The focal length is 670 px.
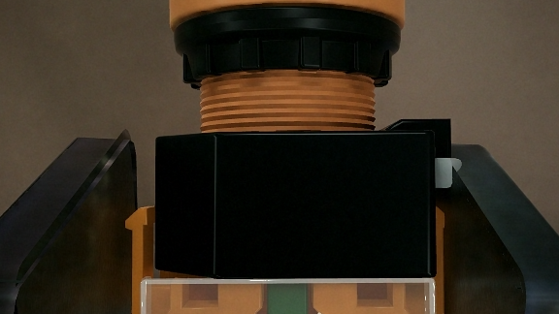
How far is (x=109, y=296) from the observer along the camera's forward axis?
7.4 cm

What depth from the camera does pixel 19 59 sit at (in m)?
0.193

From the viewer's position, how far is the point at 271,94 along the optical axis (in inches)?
2.92

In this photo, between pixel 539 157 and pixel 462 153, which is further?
pixel 539 157

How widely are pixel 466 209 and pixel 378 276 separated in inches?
0.46

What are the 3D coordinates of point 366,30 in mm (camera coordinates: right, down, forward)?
(10, -14, 74)

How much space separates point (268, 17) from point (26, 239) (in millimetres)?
33

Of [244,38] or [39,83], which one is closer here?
[244,38]

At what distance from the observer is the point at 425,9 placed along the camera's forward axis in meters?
0.190

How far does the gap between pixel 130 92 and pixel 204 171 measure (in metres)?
0.126

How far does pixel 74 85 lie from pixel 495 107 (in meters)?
0.119

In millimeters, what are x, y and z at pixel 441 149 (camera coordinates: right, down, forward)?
(18, -1, 75)

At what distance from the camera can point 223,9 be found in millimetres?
74

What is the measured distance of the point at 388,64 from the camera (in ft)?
0.262

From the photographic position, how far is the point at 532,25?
0.188m

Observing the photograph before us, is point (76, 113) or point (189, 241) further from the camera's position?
point (76, 113)

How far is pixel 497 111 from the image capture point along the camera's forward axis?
0.610ft

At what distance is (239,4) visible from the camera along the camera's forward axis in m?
0.072

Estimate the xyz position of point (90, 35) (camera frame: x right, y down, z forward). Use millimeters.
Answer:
(-54, -35, 193)

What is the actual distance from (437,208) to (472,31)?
0.128m

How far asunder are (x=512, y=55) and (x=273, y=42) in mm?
134
